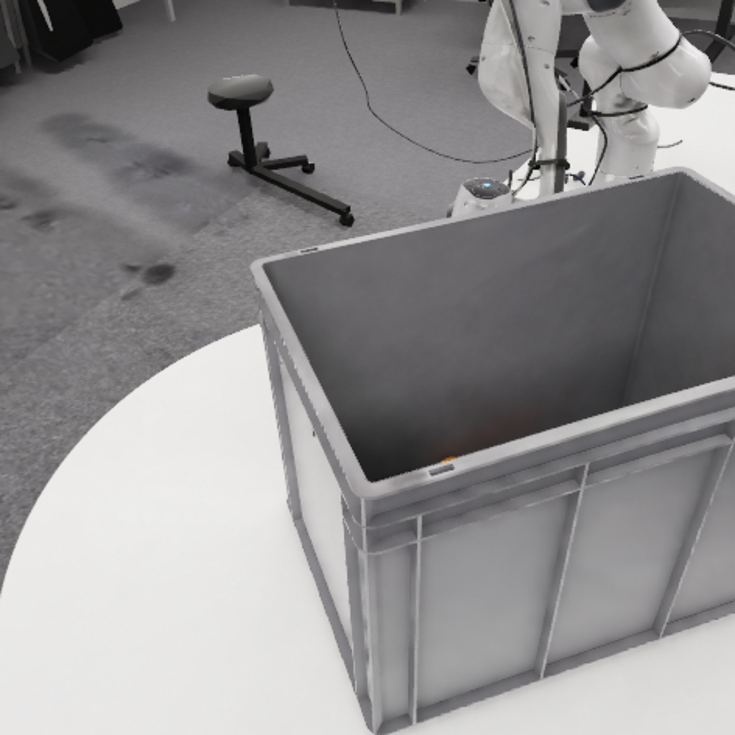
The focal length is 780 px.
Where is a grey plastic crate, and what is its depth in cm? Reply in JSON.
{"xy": [645, 386], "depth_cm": 120.4}
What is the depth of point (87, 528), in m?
1.179
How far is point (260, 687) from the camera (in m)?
0.961
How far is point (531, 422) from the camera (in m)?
1.233
